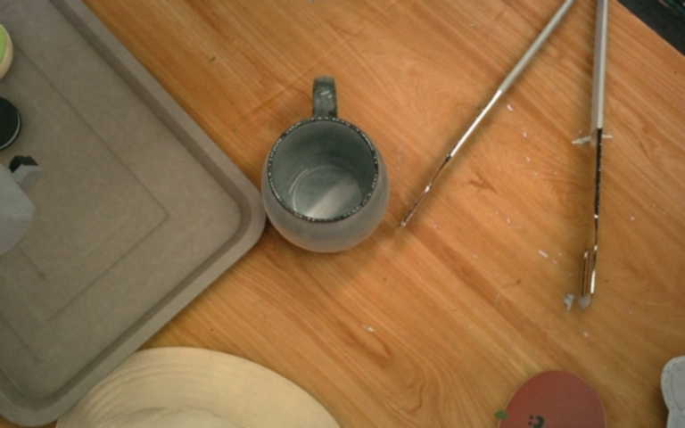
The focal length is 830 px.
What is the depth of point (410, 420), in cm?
63.9
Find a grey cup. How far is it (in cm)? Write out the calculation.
Location: (310, 188)
Endpoints: (289, 127), (360, 242)
Span in the image = sqrt((360 - 289)^2 + (242 - 127)^2) = 135 px
Physical span: about 10.1 cm
Depth = focal length * physical span / span in the image = 830 * 10.1 / 135 = 62.1 cm
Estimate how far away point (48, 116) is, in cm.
69.9
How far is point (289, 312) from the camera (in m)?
0.660
